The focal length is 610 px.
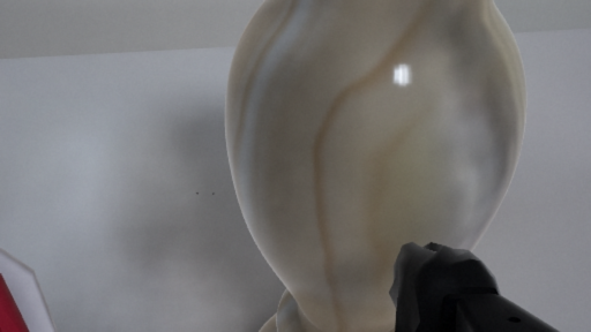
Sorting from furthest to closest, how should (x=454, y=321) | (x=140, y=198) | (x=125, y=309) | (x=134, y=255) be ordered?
(x=140, y=198)
(x=134, y=255)
(x=125, y=309)
(x=454, y=321)

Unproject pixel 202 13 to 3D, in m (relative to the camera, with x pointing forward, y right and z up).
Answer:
(0.764, -0.116, 0.191)

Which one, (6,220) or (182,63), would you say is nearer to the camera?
(6,220)

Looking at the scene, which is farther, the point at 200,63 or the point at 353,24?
the point at 200,63

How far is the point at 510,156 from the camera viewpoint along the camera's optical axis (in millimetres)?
133

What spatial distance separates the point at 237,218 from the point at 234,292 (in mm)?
46

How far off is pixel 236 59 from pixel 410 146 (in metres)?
0.047

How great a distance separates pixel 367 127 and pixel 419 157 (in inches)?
0.47

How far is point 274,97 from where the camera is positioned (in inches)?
4.92

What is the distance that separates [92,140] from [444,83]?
277 millimetres

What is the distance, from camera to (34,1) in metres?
0.747

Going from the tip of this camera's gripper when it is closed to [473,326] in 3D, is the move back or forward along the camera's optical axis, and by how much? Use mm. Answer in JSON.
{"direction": "back", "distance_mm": 29}

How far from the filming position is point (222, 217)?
307 millimetres

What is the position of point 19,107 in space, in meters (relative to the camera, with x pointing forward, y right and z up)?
(0.376, -0.170, 0.036)

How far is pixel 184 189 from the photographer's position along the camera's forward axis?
32.2 cm

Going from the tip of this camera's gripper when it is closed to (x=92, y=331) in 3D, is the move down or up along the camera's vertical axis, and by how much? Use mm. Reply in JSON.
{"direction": "down", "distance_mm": 50}

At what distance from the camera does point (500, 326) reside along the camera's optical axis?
0.248ft

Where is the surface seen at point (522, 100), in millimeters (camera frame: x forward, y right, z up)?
(132, 49, 14)

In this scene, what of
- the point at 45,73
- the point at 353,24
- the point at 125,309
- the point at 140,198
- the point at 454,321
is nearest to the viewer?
the point at 454,321

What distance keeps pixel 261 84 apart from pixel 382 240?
0.138 feet

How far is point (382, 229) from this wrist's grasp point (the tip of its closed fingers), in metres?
0.030

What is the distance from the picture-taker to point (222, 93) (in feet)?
1.281

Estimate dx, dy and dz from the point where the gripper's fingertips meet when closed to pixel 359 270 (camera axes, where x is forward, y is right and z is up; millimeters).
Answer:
(34, 15, -5)

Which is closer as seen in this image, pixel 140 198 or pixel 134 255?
pixel 134 255

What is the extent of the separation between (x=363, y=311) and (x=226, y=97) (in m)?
0.066

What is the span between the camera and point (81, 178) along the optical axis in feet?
1.075

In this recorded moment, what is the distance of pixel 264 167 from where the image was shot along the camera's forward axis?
5.19 inches
